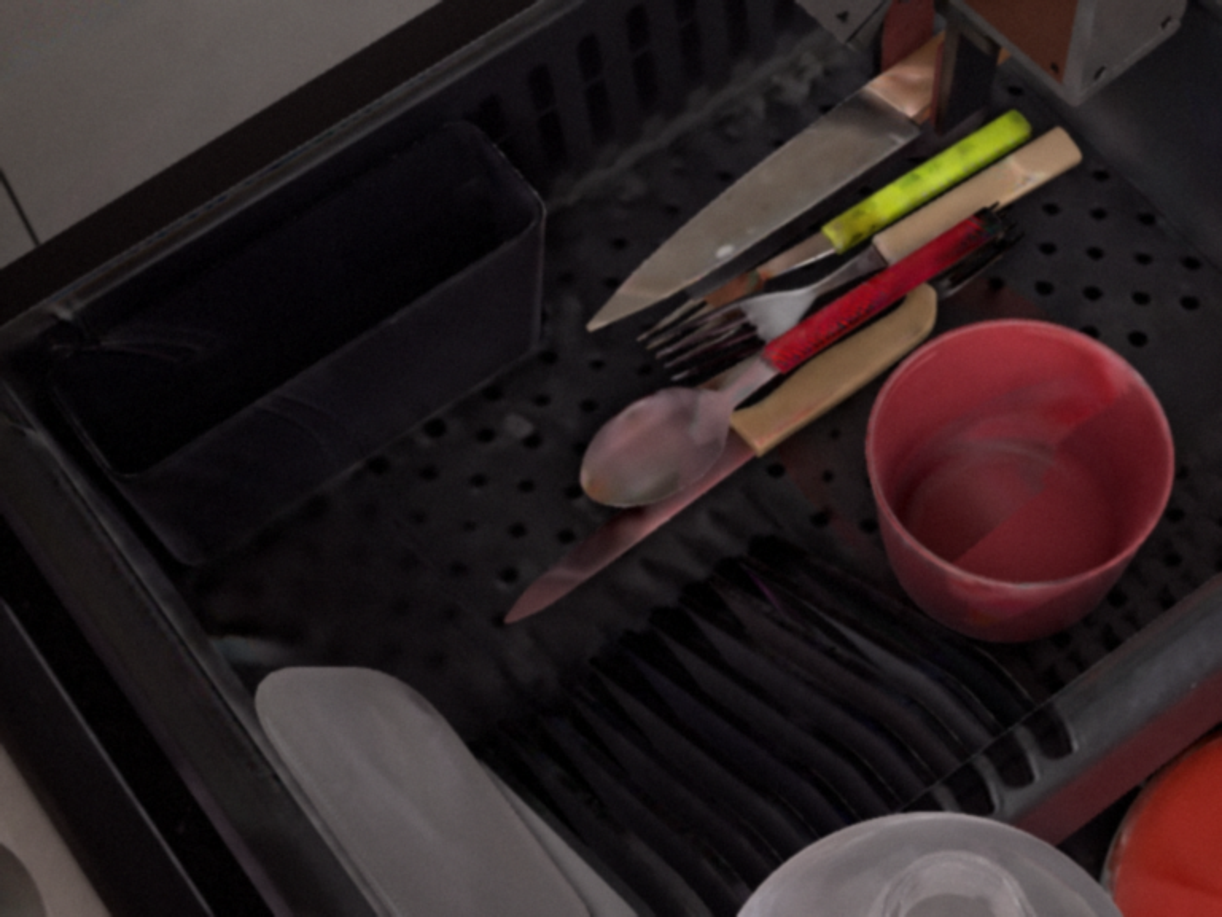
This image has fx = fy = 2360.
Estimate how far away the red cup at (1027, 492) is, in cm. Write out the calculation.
Physical span: about 11.1 cm
Endpoints: (992, 320), (1056, 631)
Apparent span = sqrt((1056 - 992)^2 + (631 - 320)^2) = 318 px
Depth = focal length * physical span / apparent span = 2360 * 11.1 / 318 = 82.4 cm
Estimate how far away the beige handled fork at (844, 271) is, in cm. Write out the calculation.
Physical span: about 19.1 cm
Endpoints: (663, 367), (1078, 149)
Apparent span = sqrt((1078 - 663)^2 + (367 - 149)^2) = 469 px
Depth = focal length * physical span / apparent span = 2360 * 19.1 / 469 = 96.1 cm
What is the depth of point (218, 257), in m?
0.844
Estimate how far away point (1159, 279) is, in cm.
91.5
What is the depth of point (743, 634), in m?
0.821
